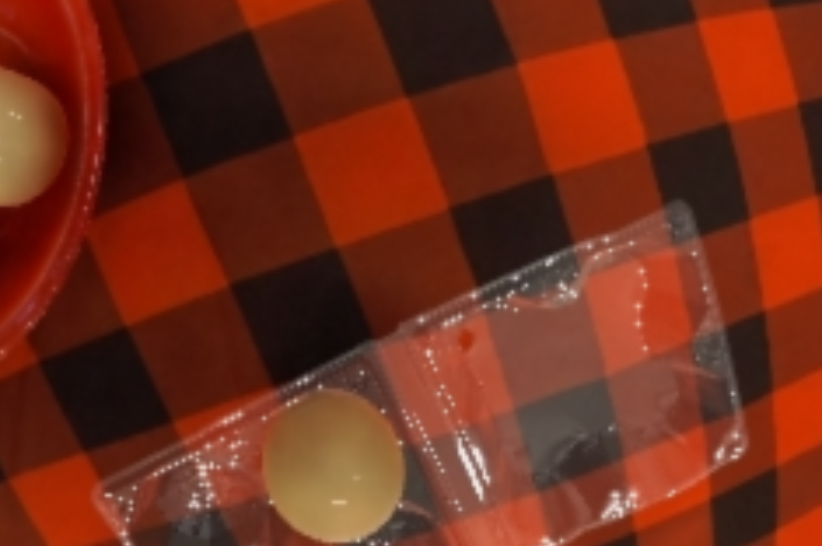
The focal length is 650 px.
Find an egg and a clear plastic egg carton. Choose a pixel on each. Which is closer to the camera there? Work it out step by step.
Egg: at (341, 456), depth ≈ 17.6 cm
Clear plastic egg carton: at (564, 411), depth ≈ 23.6 cm
Comparison: 17.6 < 23.6
Closer to the camera: egg
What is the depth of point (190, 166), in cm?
21.2
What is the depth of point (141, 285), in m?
0.224
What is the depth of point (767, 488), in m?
0.253
